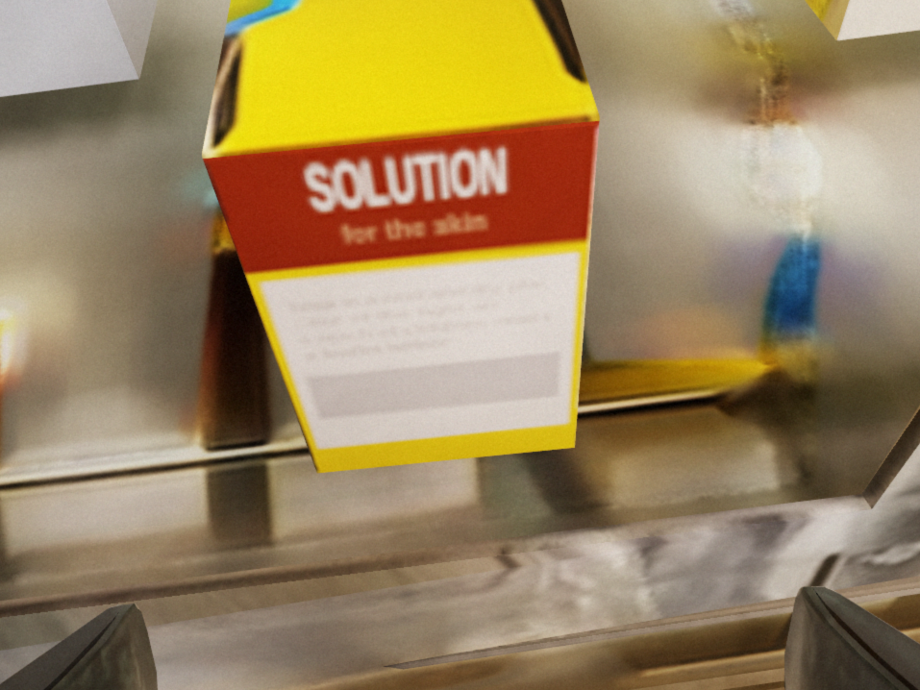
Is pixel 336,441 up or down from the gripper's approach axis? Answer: down
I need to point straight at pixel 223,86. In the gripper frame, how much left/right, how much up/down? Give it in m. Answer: left 0.034 m / up 0.054 m
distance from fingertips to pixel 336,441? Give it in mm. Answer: around 75 mm
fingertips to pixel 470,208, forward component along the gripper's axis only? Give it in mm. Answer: around 46 mm
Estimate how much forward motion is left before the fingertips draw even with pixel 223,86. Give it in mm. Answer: around 54 mm
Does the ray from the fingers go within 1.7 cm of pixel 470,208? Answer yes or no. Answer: no
